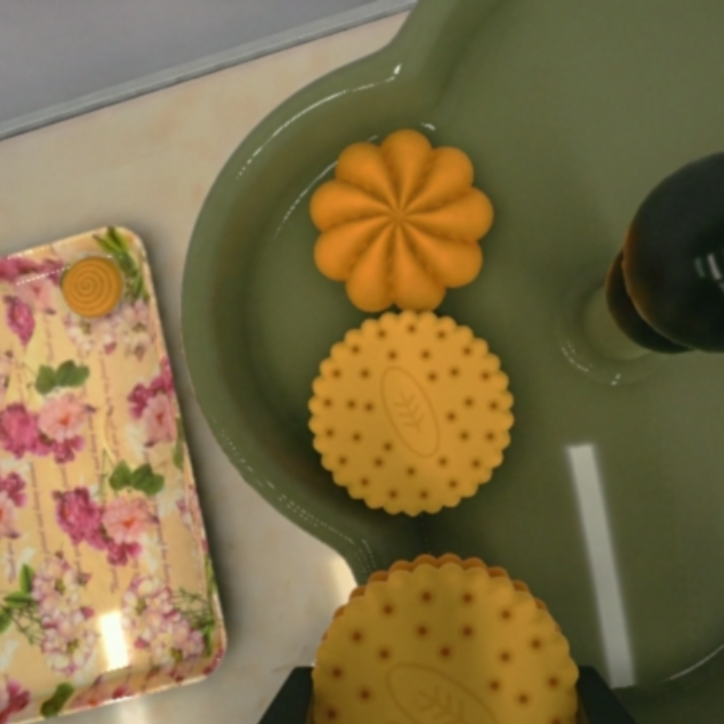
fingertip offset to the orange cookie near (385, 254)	left by 10 millimetres; up by 58 millimetres; forward by 72 millimetres
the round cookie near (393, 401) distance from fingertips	59 millimetres
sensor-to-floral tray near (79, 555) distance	421 millimetres
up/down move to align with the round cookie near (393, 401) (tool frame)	up by 30 millimetres
